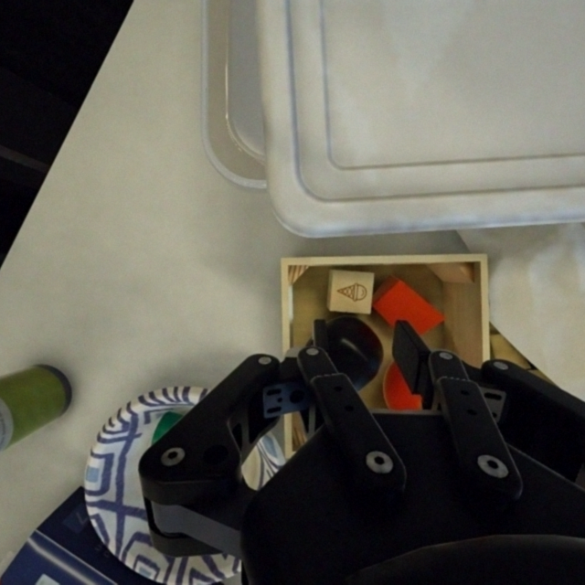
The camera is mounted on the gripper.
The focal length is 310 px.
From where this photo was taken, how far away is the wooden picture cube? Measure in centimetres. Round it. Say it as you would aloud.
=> twenty-one centimetres
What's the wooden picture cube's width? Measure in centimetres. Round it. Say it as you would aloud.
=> three centimetres
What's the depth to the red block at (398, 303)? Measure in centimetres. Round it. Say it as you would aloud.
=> twenty-two centimetres
